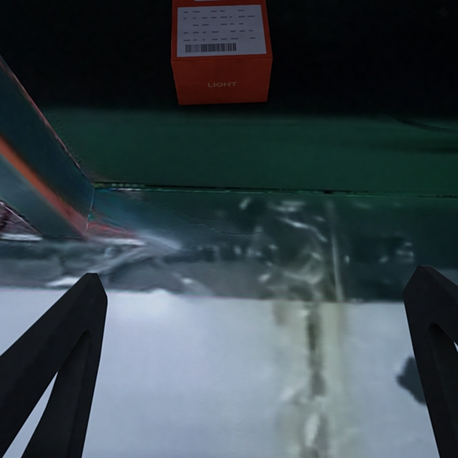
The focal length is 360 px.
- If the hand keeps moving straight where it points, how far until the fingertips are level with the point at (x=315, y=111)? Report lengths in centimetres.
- 28.9 centimeters.
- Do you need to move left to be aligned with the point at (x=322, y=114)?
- No.
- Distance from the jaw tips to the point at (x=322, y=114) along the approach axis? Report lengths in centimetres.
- 28.5 centimeters.
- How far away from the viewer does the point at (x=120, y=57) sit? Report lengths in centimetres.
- 40.6 centimeters.
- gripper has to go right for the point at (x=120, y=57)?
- No.
